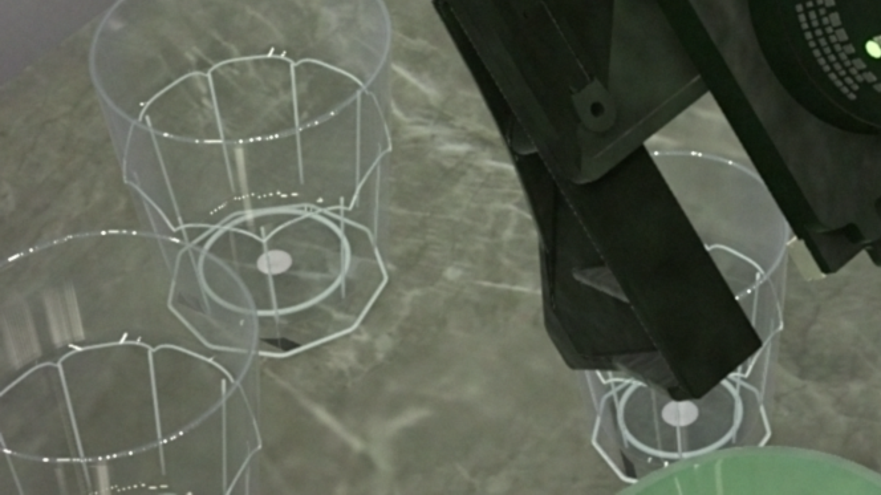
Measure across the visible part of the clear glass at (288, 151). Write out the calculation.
True span ≈ 7.4 cm
Endpoints: (115, 150), (388, 153)
Span in pixels = √((388 − 115)² + (153 − 150)²) = 273 px
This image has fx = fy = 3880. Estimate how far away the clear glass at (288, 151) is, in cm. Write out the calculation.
Distance from the camera = focal length × true span / span in pixels = 3880 × 7.4 / 273 = 105.2 cm
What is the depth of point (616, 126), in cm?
77.8
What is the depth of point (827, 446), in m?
1.056
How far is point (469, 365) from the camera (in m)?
1.085
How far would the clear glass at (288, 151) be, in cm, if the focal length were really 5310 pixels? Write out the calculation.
Distance from the camera = focal length × true span / span in pixels = 5310 × 7.4 / 273 = 143.9 cm
